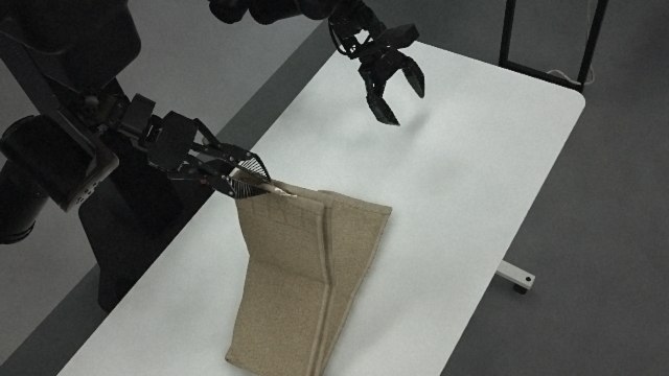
Query: In this image, is the spot at column 52, row 278 over 1 m away from the camera? Return a boolean.
Result: True
Query: The spot at column 633, row 169 to the spot at column 523, row 146, how far in m? Roughly is fine.
Result: 1.1
Query: The spot at column 582, row 279 is how far from the camera in m? Roughly is fine.
Result: 2.0
Query: Could you check which is nearer to the camera, the spot at column 633, row 169 or the spot at column 440, row 135?
Result: spot at column 440, row 135
Query: Is the spot at column 226, row 124 nearer to the point the photo was taken from than the spot at column 523, row 146? Return a boolean.
Result: False
